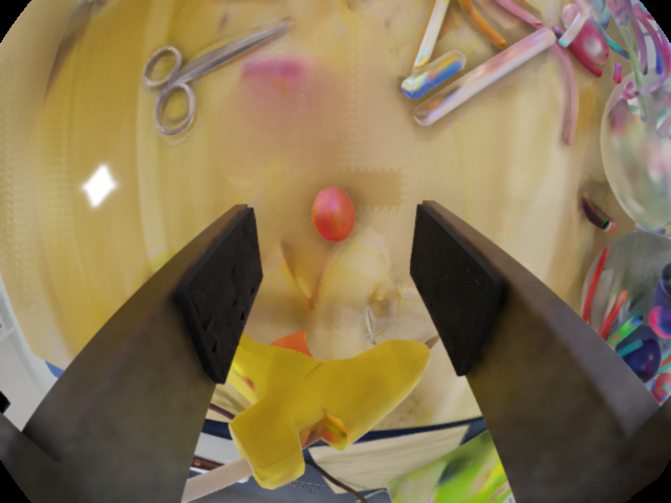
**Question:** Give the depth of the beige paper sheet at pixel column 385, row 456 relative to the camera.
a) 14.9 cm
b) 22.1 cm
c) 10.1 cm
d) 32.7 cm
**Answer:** b

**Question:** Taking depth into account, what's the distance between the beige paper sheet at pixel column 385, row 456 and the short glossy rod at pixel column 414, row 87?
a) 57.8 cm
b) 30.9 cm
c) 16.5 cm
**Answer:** b

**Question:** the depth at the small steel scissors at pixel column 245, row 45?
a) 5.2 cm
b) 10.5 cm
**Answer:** b

